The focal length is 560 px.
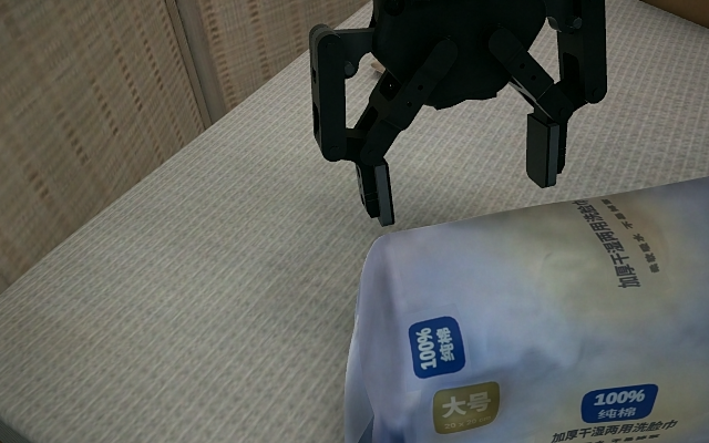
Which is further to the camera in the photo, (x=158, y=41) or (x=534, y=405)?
(x=158, y=41)

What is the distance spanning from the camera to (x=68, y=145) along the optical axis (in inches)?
22.86

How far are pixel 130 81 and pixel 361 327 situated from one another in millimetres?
552

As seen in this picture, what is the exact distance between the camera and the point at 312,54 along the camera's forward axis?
0.258m

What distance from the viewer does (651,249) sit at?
25.1 cm

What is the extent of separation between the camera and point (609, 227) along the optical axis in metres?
0.263

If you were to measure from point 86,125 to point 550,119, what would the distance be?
505 millimetres

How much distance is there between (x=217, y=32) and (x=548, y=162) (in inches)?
28.55

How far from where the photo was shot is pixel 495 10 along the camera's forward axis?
0.833ft

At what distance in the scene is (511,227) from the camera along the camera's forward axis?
26.5 centimetres

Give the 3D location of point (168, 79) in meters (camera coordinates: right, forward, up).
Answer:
(-0.266, 0.811, 0.204)

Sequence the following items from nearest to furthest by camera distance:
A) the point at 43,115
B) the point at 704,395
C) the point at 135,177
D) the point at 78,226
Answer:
the point at 704,395
the point at 43,115
the point at 78,226
the point at 135,177

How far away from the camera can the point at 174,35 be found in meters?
0.829

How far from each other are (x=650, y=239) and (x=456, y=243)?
8.6cm

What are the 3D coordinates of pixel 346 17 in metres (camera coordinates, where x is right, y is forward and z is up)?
(-0.015, 1.031, 0.373)

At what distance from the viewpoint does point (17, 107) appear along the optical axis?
1.678ft

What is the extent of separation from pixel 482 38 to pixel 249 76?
77.3cm

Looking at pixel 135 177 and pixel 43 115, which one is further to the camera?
pixel 135 177

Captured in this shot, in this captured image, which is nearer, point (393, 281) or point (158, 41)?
point (393, 281)

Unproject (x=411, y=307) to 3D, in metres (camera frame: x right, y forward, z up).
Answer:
(0.025, 0.243, -0.037)

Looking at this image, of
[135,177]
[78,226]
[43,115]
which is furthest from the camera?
[135,177]

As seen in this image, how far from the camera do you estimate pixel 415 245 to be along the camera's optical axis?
0.267 meters

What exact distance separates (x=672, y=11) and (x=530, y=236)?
19.54 inches
